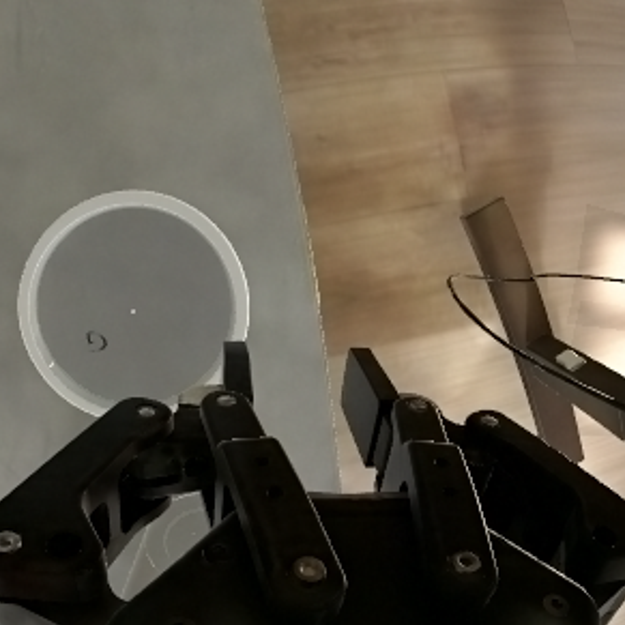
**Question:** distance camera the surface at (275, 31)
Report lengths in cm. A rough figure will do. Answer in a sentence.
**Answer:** It's roughly 78 cm from the lens.

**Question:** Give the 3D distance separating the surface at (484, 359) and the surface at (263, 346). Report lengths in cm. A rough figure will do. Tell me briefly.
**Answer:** About 81 cm.

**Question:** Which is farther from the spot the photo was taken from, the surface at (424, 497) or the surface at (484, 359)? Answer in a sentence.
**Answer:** It's the surface at (484, 359).

